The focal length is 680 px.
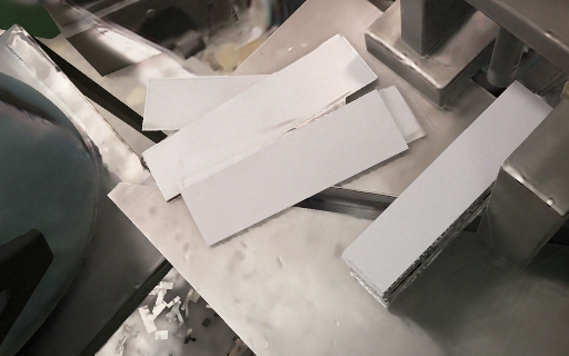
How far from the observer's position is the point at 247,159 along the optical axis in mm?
552

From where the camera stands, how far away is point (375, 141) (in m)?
0.540

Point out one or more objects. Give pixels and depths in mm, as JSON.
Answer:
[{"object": "loose grey metal strips", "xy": [176, 107], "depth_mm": 583}, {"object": "stacked strips", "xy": [399, 243], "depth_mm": 430}]

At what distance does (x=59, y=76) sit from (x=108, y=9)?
602 millimetres

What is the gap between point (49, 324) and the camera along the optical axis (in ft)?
2.329

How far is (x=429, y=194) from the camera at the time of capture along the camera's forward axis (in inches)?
17.19

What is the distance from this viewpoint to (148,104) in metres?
0.589

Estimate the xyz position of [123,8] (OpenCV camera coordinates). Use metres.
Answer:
(-0.318, -0.335, 1.350)

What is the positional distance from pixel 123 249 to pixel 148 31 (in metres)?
0.807

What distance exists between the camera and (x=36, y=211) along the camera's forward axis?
598mm

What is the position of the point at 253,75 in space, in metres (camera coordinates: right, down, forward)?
(-0.026, -0.087, 0.580)

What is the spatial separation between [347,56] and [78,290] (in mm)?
377

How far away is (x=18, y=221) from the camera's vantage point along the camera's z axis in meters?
0.569

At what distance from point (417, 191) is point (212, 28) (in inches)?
44.52

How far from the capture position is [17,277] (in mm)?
175

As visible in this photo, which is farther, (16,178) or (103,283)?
(103,283)

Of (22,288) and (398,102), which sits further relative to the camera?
(398,102)

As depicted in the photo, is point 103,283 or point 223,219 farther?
point 103,283
